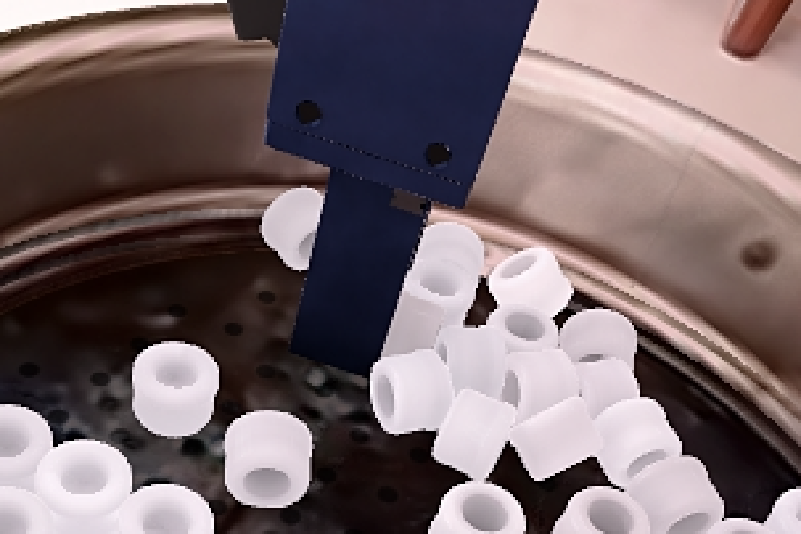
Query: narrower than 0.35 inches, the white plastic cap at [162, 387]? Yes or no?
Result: no
